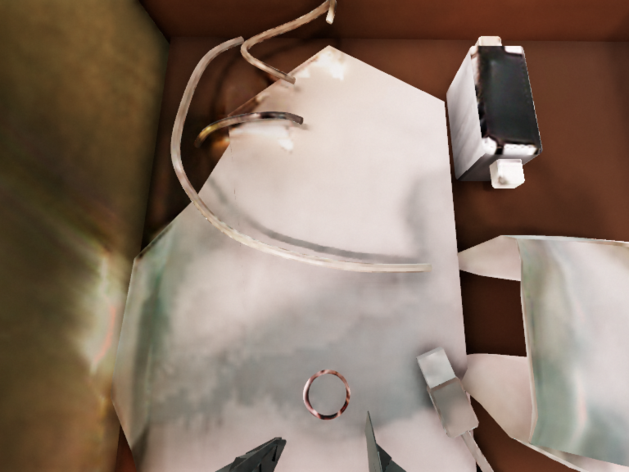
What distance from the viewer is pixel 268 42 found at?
167mm

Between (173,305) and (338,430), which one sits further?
(173,305)

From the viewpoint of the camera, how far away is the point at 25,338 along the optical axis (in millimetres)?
99

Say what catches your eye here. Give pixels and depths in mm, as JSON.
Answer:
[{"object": "black charger", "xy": [490, 138], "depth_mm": 101}, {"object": "grey usb cable", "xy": [452, 422], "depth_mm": 93}]

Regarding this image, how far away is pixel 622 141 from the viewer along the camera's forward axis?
0.406ft

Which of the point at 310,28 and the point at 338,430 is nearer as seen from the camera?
the point at 338,430

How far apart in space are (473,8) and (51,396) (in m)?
0.268

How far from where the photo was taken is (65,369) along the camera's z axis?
0.110 meters

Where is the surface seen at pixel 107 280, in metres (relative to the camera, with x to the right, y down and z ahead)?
(-0.089, 0.020, 0.129)

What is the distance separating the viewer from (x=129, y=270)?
14.1 cm

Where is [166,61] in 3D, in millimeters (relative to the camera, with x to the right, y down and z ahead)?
(-90, -112, 178)

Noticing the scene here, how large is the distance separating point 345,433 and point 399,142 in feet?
0.467

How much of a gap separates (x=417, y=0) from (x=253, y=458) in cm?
21.6

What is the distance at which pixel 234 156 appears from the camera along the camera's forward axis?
144 mm

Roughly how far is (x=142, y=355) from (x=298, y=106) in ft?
0.477

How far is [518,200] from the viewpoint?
126 mm

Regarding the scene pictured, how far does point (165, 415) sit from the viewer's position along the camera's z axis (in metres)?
0.119

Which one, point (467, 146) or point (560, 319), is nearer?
point (560, 319)
